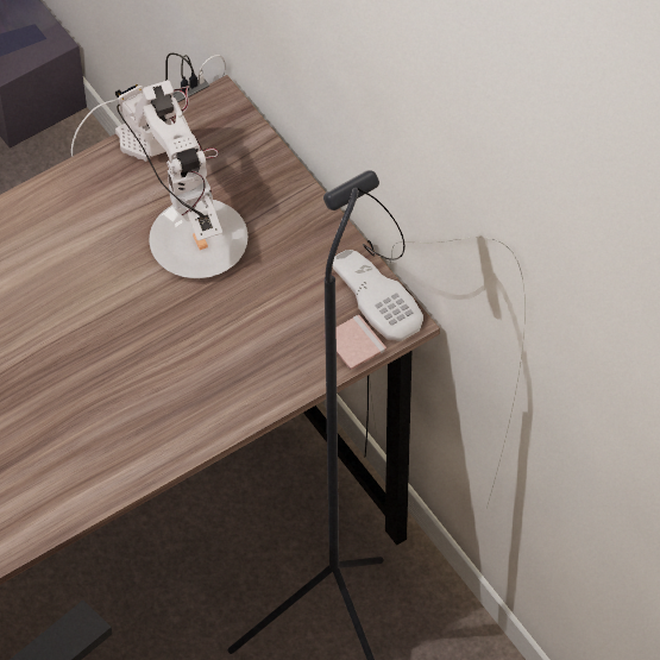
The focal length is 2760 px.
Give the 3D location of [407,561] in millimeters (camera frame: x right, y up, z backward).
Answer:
(150, -450, -5362)

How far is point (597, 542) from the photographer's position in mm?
4653

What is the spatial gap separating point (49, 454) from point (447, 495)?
2.954 feet

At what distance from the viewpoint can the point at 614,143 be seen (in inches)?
151.99

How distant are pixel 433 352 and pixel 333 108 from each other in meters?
0.481

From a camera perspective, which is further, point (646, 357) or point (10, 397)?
point (10, 397)

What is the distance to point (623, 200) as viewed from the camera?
12.870 ft

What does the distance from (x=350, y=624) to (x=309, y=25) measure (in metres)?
1.253

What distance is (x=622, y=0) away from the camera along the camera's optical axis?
3.634 metres

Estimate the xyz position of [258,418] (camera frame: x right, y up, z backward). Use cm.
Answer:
(-12.1, -14.9, -467.5)

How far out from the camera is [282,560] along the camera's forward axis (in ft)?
17.606

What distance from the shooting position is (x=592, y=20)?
147.09 inches

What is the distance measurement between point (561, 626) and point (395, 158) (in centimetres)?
96.5

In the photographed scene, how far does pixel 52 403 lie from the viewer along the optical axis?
4695mm

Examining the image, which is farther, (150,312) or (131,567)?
(131,567)

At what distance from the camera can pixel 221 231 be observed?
186.64 inches

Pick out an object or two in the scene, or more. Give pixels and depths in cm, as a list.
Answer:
- remote control (382, 307): 477.3 cm
- notebook (351, 350): 474.1 cm

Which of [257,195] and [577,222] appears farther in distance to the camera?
[257,195]
